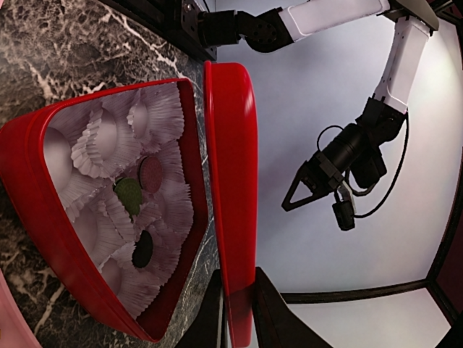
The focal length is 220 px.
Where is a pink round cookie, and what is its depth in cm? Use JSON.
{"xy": [148, 177], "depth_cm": 21.2}
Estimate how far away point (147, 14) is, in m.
0.199
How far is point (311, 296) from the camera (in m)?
0.660
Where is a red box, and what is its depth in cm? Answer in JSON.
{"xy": [16, 163], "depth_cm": 6.2}
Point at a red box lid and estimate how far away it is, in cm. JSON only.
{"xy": [234, 194], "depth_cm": 6.2}
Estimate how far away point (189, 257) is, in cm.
23.0
